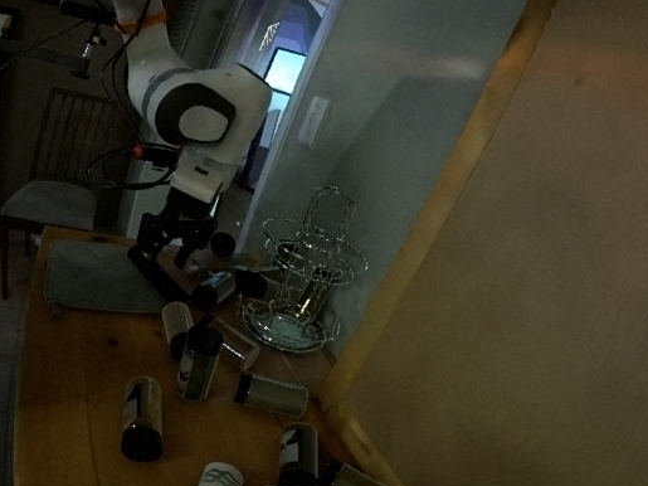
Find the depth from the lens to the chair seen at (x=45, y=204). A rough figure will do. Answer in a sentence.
The camera sees the chair seen at (x=45, y=204) at a depth of 1.56 meters.

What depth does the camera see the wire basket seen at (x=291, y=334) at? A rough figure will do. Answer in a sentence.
The camera is separated from the wire basket seen at (x=291, y=334) by 0.69 meters.

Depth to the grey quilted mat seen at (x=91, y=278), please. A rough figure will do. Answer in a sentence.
The estimated depth of the grey quilted mat seen at (x=91, y=278) from the camera is 0.59 meters.

